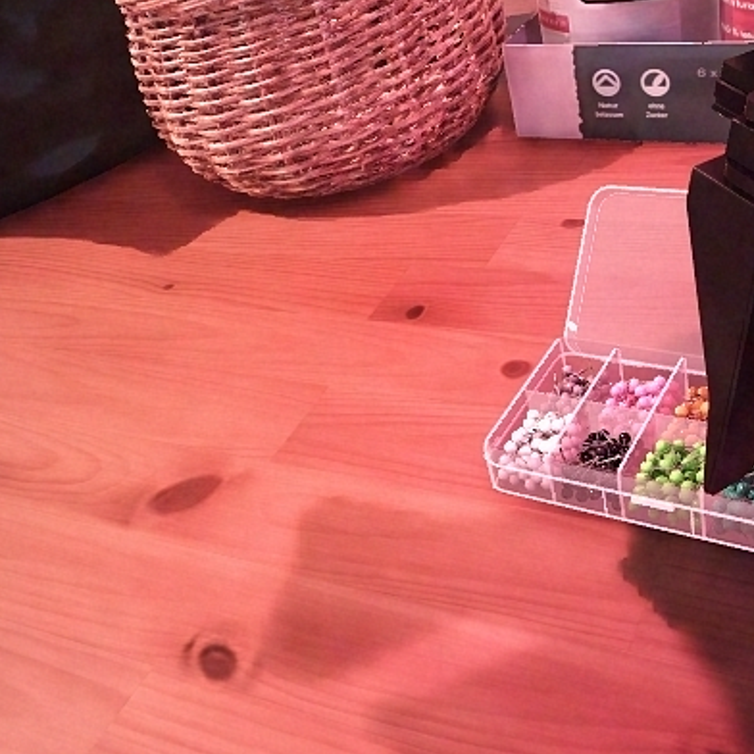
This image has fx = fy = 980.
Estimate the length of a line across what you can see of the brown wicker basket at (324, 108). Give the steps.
True span ≈ 19.9 cm
Edges: (138, 83), (498, 83)
Apparent span = 498 − 138 = 360 px
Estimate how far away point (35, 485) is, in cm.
39.7
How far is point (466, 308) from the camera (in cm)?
43.3
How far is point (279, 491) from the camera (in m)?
0.364
